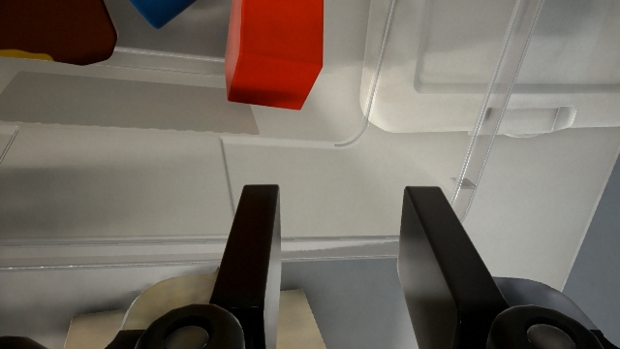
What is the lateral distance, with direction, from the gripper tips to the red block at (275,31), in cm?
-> Left by 1.9cm
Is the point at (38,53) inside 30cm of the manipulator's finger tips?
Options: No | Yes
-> Yes
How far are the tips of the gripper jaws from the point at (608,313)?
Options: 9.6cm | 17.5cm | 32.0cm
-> 32.0cm
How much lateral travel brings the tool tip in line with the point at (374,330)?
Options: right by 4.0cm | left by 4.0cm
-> right by 4.0cm
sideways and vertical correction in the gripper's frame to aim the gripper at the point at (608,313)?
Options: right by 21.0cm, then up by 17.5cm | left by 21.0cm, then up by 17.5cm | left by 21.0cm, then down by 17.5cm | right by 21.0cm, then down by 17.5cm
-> right by 21.0cm, then down by 17.5cm
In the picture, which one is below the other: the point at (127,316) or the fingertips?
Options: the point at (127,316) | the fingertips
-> the point at (127,316)
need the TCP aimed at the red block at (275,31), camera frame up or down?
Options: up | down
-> up
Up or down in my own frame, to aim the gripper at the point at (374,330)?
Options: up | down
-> down
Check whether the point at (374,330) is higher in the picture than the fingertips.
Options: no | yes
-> no
